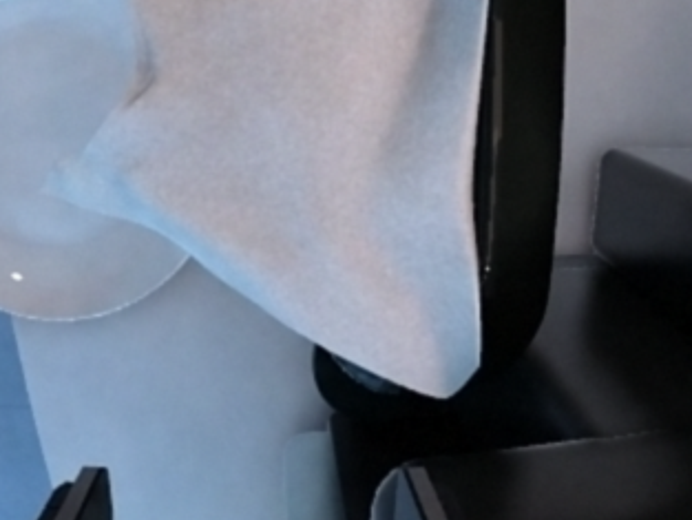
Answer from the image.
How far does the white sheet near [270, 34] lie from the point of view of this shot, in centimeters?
approx. 20.8 centimeters
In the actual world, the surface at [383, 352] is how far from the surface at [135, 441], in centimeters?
approx. 34.1 centimeters
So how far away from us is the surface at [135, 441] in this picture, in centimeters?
approx. 51.8 centimeters
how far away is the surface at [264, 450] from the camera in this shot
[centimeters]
approx. 53.5 centimeters
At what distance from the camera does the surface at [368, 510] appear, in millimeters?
approx. 410 millimeters
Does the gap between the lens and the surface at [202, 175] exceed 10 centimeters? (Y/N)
Y
